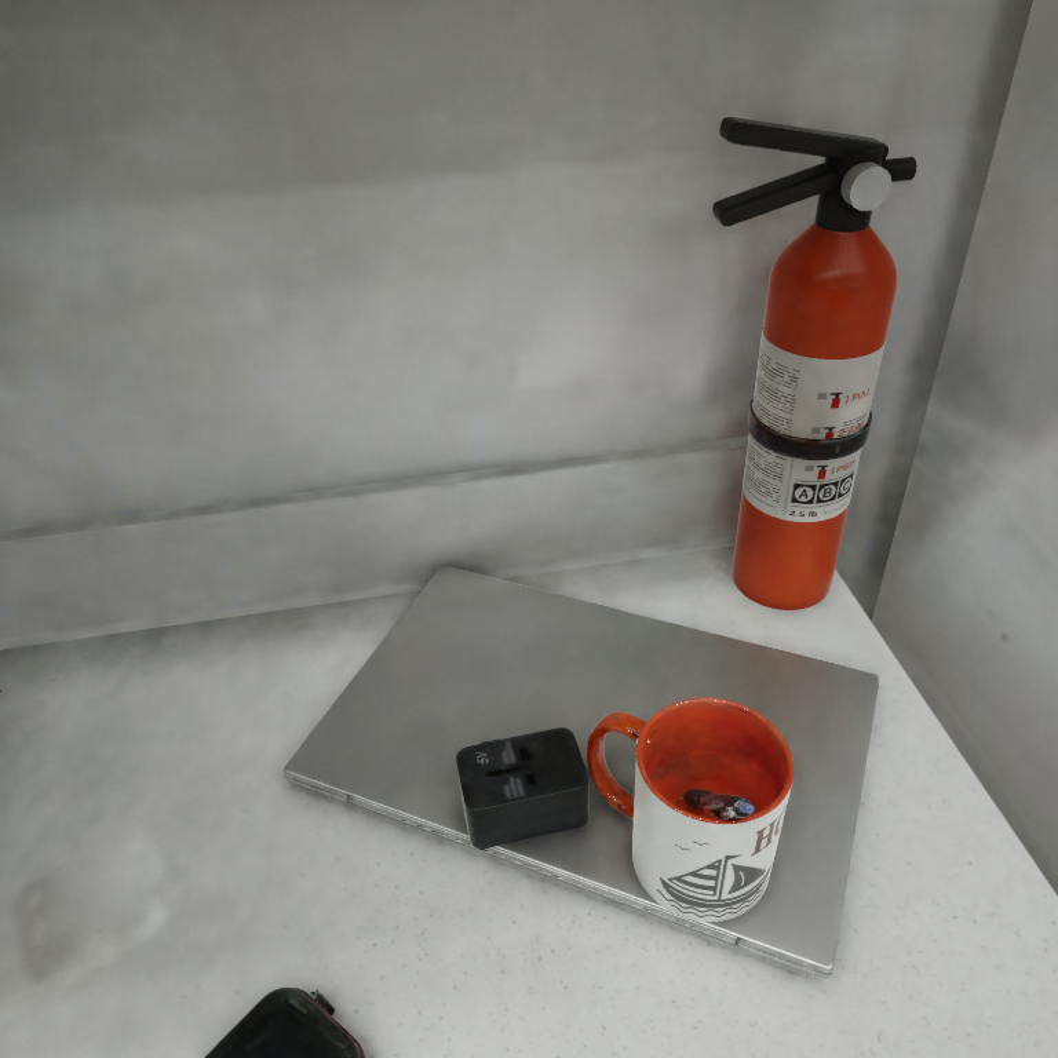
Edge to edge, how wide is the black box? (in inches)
3.0
